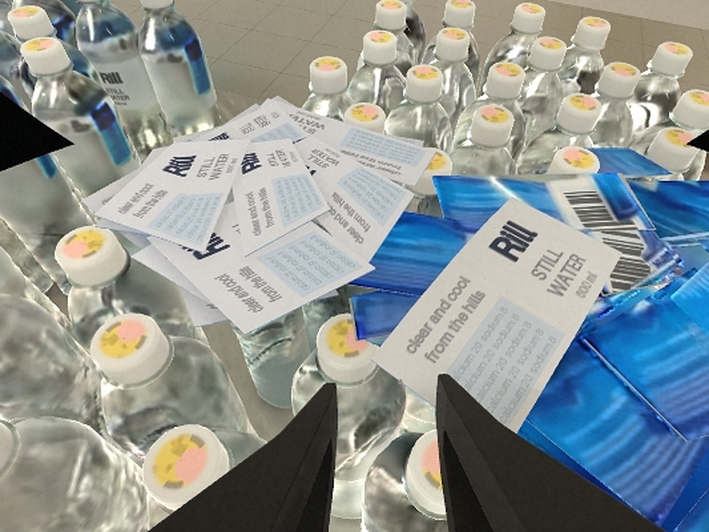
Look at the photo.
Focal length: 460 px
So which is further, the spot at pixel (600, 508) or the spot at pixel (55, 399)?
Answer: spot at pixel (55, 399)
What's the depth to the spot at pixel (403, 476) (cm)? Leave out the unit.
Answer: 18.1
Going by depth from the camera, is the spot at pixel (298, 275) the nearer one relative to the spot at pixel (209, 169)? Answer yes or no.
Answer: yes
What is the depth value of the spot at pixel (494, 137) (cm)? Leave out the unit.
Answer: 30.8
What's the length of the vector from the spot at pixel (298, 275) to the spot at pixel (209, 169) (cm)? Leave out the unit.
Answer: 8.4
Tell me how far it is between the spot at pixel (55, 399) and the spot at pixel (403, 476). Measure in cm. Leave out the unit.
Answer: 21.7
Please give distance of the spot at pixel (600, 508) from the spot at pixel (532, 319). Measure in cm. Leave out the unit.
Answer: 11.5
